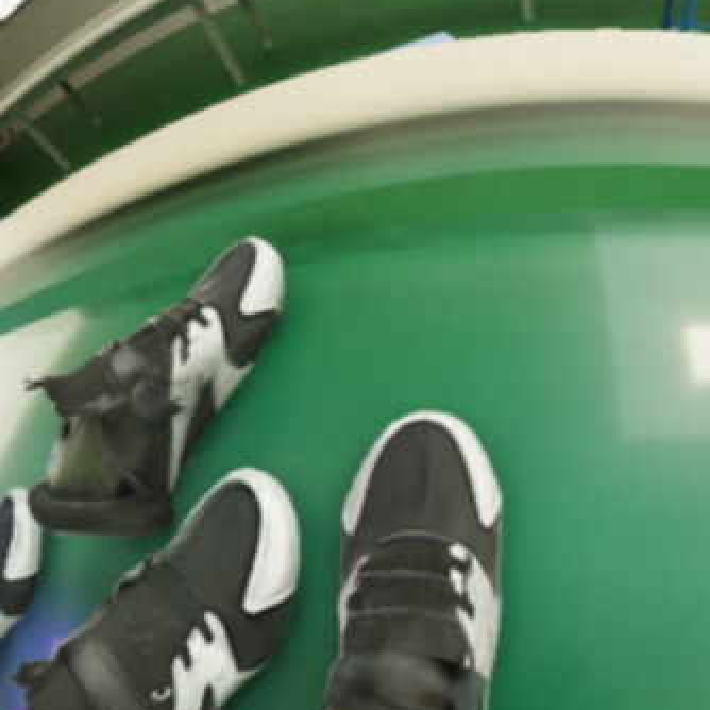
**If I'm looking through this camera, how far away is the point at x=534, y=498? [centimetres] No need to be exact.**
Roughly 24 centimetres.

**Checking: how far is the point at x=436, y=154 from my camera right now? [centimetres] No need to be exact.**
That's 35 centimetres.

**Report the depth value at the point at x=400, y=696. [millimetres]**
Approximately 139 millimetres.

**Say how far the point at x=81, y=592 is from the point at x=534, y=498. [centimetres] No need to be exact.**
Close to 34 centimetres.

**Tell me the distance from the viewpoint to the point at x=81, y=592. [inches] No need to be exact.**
Close to 13 inches.

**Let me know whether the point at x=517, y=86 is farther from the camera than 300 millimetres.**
Yes.

